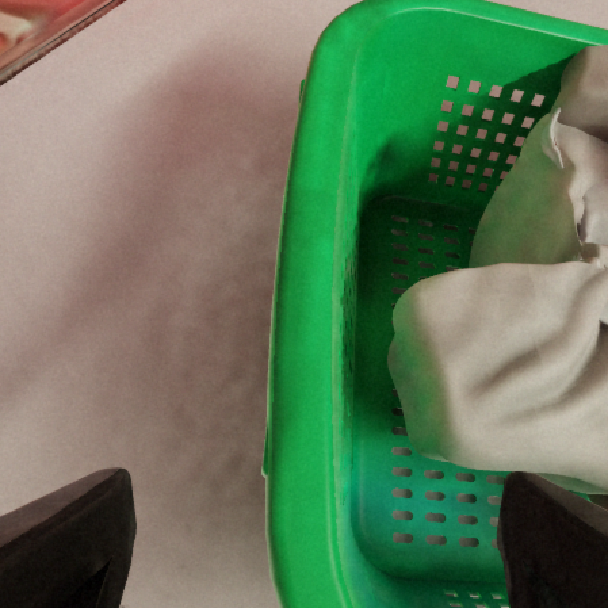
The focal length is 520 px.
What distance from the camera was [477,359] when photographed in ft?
0.493

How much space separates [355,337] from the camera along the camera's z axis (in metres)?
0.247

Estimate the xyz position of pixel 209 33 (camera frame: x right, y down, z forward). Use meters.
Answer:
(-0.058, -0.165, 0.325)

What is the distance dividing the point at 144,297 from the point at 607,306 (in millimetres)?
192

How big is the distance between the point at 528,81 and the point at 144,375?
0.713 ft

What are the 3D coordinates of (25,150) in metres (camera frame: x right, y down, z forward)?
(-0.139, -0.076, 0.268)

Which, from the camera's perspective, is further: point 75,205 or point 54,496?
point 75,205

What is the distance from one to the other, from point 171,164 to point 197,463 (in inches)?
6.13

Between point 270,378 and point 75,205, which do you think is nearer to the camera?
point 270,378

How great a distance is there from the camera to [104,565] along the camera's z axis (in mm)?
72

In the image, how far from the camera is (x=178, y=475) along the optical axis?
21.5cm

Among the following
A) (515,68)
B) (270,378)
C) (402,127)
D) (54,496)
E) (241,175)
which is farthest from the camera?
(241,175)

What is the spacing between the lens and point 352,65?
0.188m

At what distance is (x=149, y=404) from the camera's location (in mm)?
226

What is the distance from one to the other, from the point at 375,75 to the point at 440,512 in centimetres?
19.0

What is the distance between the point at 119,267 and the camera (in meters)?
0.250

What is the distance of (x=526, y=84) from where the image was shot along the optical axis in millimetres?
236
